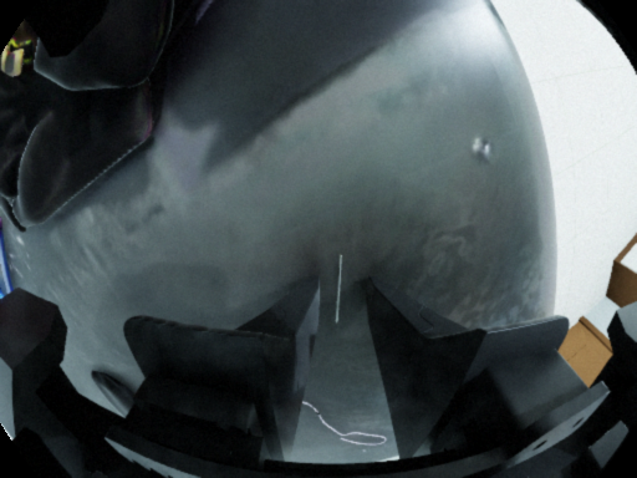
The spot at pixel (536,379) lies at roughly 30mm from the camera.
The estimated depth of the spot at pixel (178,405) from the camera is 33mm.
Between the spot at pixel (113,106) and the spot at pixel (442,402), the one that comes first in depth is the spot at pixel (442,402).
